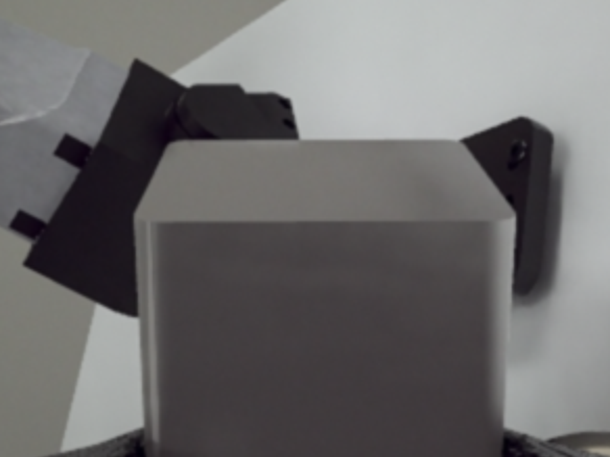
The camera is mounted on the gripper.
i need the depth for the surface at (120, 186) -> About 0.375 m
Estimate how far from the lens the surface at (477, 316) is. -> About 0.167 m
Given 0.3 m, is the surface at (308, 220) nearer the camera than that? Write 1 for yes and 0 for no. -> 1
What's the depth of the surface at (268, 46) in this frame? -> About 0.700 m
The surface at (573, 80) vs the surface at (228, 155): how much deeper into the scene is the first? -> About 0.223 m
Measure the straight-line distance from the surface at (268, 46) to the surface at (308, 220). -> About 0.550 m
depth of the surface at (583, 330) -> About 0.381 m
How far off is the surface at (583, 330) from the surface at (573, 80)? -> About 0.106 m
